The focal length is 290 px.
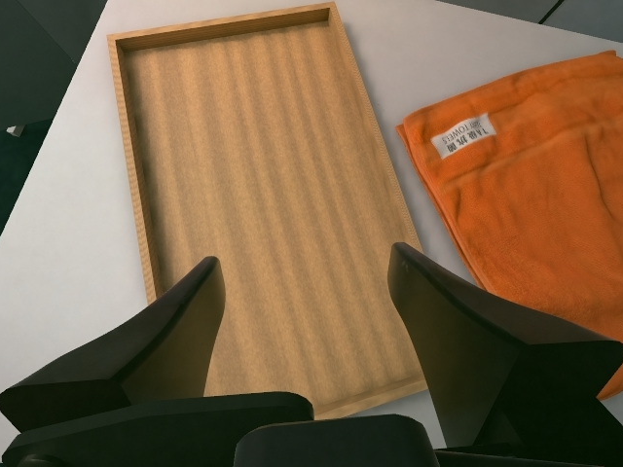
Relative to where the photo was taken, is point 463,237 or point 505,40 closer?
point 463,237

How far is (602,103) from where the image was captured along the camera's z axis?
365 mm

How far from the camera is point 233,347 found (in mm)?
271

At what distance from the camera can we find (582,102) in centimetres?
36.2

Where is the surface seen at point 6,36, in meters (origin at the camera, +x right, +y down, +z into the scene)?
(-0.827, -0.534, 0.783)

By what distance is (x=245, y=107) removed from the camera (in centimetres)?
32.7

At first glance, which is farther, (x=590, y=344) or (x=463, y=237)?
(x=463, y=237)

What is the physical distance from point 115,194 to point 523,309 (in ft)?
1.145

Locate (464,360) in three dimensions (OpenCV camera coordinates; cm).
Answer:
(3.9, 3.2, 7.5)

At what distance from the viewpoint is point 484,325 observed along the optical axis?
0.219ft

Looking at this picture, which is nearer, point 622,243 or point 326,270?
point 326,270

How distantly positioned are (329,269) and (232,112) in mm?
204

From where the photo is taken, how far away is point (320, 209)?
0.308 meters

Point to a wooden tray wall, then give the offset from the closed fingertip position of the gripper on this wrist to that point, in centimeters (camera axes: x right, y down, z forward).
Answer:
[282,21], offset (-3.2, -26.6, 22.2)

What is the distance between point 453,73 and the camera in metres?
0.371

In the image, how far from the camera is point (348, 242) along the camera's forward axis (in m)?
0.302

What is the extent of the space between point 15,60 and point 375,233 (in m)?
1.192

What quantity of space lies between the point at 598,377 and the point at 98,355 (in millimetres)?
106
